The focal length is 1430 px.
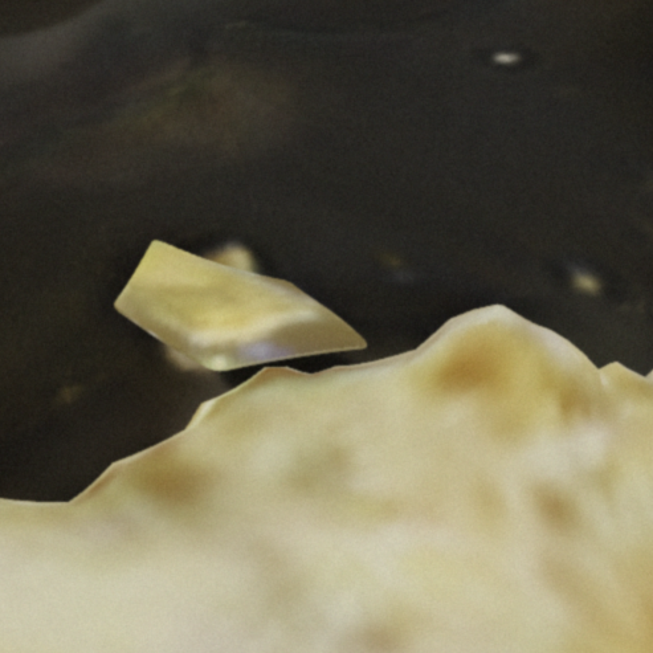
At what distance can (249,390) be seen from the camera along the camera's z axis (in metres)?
0.168

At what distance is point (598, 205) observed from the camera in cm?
20.7

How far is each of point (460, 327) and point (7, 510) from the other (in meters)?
0.054

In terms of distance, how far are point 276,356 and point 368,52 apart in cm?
6.7

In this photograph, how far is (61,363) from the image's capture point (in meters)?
0.193

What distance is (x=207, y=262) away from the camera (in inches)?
7.65

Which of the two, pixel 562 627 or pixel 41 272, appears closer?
pixel 562 627

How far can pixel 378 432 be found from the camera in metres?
0.161

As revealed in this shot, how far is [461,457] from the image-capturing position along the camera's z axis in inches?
6.18

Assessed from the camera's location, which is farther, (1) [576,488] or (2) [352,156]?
(2) [352,156]

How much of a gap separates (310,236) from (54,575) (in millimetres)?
74

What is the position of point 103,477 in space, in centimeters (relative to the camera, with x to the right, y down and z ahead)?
(-2.5, 1.7, 16.1)

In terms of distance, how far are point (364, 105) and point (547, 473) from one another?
0.084 metres

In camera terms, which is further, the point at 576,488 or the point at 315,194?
the point at 315,194

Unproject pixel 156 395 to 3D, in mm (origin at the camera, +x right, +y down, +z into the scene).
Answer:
(-22, 9, 189)

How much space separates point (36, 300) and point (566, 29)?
0.096 metres

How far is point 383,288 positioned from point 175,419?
0.035 m

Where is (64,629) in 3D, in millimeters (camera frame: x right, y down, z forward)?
(-26, 30, 143)

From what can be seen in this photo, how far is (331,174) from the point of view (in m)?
0.212

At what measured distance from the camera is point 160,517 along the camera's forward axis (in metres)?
0.155

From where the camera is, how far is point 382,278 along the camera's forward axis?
0.656ft
